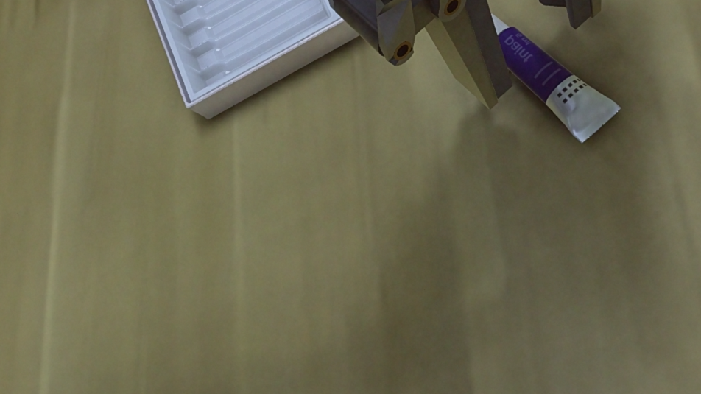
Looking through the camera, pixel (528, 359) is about 25 centimetres away.
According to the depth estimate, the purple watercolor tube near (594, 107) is 27 centimetres from the camera.
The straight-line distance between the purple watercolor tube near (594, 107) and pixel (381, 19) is 11 centimetres.
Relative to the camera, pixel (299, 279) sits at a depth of 29 centimetres.
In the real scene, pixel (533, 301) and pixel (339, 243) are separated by 8 centimetres, point to point.
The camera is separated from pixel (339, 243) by 29 centimetres.
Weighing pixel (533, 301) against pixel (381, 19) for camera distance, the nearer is pixel (381, 19).
